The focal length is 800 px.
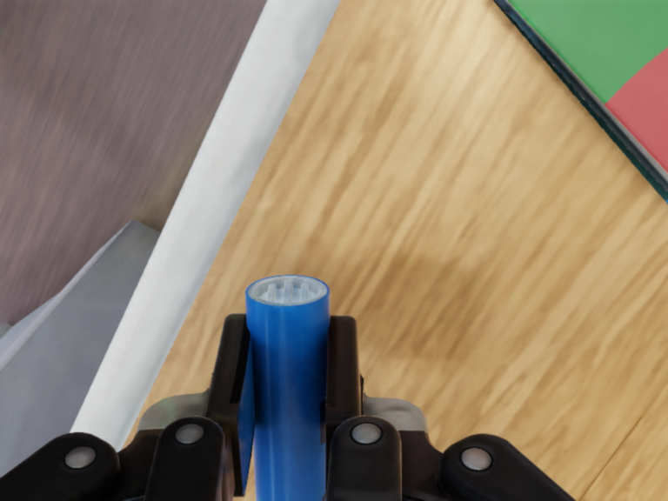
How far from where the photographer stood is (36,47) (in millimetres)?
927

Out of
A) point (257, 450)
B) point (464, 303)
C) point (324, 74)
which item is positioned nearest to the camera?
point (257, 450)

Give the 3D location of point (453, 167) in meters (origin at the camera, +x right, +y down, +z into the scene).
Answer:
(0.033, -0.023, 0.217)

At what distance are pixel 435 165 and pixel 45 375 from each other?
513 mm

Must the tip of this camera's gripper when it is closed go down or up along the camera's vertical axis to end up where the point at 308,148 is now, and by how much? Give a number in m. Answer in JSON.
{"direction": "up", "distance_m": 0.051}

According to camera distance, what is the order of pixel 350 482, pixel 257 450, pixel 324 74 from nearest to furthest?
pixel 350 482 < pixel 257 450 < pixel 324 74

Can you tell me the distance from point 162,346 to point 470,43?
0.420ft

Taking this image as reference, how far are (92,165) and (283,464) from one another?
2.818 ft

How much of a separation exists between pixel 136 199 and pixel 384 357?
0.800 metres

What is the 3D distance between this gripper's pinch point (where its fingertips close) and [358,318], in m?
0.051

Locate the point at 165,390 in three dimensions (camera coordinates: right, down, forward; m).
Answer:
(-0.051, 0.042, 0.242)

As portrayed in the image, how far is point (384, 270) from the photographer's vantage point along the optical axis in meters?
0.227

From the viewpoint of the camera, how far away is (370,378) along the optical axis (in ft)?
0.784

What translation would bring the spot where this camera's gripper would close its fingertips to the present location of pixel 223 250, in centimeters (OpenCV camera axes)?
(-2.1, -2.3, 4.1)

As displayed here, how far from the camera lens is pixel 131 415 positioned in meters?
0.255

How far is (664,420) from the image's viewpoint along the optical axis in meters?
0.242

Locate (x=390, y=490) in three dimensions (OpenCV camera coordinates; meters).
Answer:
(0.009, 0.038, 0.128)

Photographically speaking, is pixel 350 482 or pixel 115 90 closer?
pixel 350 482

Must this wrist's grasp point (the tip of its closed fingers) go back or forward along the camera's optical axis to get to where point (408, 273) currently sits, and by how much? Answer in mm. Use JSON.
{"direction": "forward", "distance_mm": 42}

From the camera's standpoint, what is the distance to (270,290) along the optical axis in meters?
0.174

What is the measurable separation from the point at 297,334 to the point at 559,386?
10.7 cm

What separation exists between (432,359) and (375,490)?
0.111 metres

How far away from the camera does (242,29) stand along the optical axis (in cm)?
91.5

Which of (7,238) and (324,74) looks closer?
(324,74)

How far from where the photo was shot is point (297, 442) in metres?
0.175

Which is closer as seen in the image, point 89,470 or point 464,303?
point 89,470

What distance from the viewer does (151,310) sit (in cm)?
24.2
